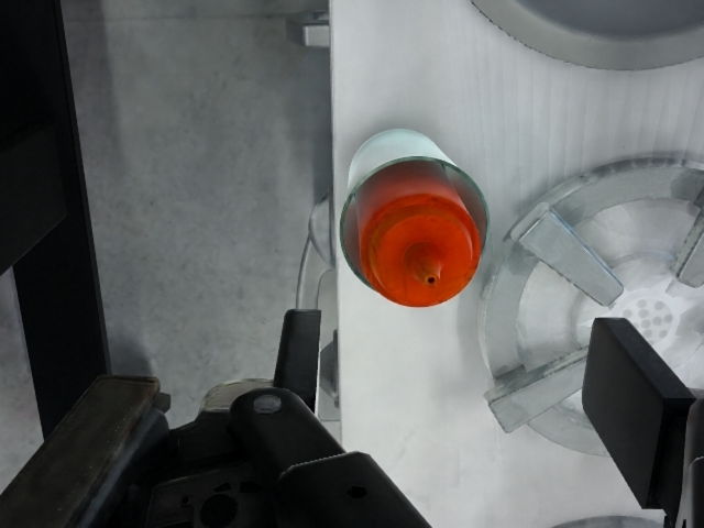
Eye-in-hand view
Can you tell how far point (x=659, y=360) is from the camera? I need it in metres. 0.146
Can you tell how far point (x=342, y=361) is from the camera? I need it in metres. 0.340
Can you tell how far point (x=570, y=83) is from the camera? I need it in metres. 0.301
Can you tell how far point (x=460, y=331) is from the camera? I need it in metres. 0.336
